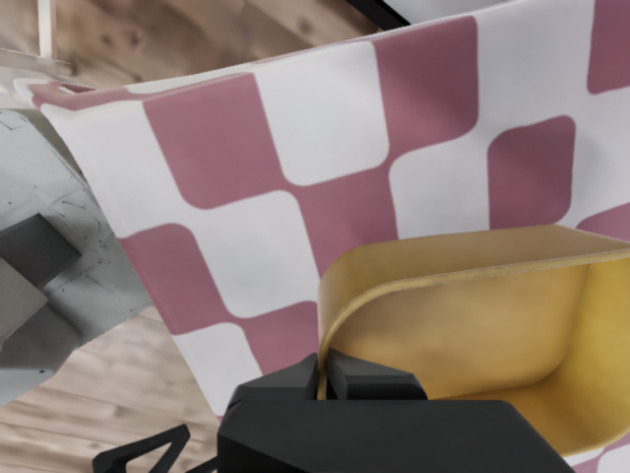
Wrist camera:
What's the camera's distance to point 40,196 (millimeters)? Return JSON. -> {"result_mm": 665}
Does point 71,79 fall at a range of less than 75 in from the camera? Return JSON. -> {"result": true}
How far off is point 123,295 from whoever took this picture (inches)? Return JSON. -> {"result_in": 30}
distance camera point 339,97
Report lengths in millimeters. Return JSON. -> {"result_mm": 194}
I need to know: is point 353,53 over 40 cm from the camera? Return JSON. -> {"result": false}
